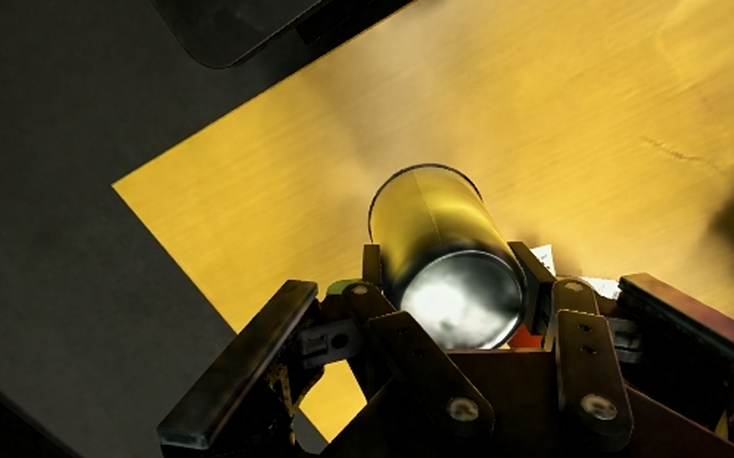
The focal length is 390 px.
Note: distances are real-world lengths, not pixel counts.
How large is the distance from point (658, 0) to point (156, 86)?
1.004m

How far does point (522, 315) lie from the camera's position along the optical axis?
0.134 m

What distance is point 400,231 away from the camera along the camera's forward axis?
15.2 centimetres

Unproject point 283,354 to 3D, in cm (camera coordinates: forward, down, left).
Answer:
(10.0, 3.2, 2.1)

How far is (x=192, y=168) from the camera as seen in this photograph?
0.285 metres

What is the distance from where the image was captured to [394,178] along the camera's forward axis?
0.208 m

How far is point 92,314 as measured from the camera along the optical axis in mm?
1201

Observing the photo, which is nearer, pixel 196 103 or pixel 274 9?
pixel 274 9

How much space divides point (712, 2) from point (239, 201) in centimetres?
32.9

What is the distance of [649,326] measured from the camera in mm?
112

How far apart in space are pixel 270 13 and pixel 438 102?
11.6cm

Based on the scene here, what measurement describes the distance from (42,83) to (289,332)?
119.3 centimetres

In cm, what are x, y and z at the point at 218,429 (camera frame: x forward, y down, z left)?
(7.3, 3.8, 2.8)

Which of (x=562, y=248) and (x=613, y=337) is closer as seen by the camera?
(x=613, y=337)

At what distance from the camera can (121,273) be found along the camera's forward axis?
114.9cm

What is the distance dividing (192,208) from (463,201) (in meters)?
0.214

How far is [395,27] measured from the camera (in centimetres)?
25.1

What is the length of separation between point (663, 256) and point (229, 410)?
0.347m

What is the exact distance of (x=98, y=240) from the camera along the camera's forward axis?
1.113 m

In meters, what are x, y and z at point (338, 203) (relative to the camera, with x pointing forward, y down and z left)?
(0.292, -0.017, 0.021)

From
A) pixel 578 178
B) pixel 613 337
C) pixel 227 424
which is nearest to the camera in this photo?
pixel 227 424

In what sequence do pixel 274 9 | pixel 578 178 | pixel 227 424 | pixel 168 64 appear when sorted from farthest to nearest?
pixel 168 64 → pixel 578 178 → pixel 274 9 → pixel 227 424

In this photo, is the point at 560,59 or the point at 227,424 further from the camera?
the point at 560,59
